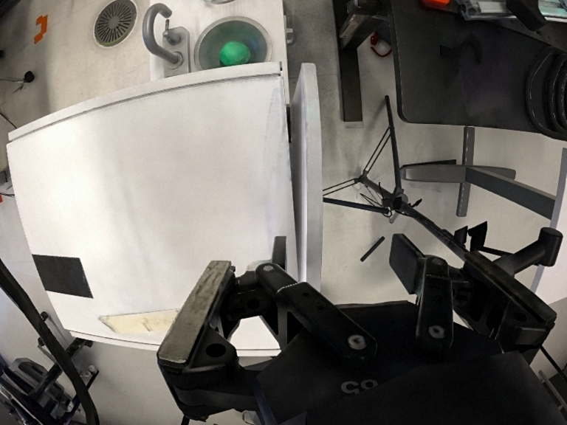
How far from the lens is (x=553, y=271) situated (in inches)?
17.44

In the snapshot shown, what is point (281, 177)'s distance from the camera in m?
0.195

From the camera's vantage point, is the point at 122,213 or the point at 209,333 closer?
the point at 209,333

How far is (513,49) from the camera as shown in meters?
0.253

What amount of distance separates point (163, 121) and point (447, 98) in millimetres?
325

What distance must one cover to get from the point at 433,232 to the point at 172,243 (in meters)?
0.420

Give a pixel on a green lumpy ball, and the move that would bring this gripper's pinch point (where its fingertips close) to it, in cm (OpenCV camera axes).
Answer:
[238, 51], offset (-12.8, -35.8, 33.0)

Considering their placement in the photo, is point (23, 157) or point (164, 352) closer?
point (164, 352)

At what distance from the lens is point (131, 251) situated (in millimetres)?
215

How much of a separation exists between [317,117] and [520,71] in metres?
0.388

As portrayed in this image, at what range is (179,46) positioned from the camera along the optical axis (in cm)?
47.5

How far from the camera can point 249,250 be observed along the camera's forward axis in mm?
213

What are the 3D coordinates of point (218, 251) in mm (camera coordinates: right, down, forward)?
(-52, 31, 214)

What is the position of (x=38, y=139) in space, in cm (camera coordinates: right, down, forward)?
(-23.6, -7.1, 18.3)

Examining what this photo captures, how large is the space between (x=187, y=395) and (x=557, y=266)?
2.691ft

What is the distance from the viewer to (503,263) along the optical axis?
23.0cm

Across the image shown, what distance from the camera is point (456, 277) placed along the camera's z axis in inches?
4.37

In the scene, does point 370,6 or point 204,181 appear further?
point 370,6

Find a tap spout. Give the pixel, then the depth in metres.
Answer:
[167,54], 0.428 metres
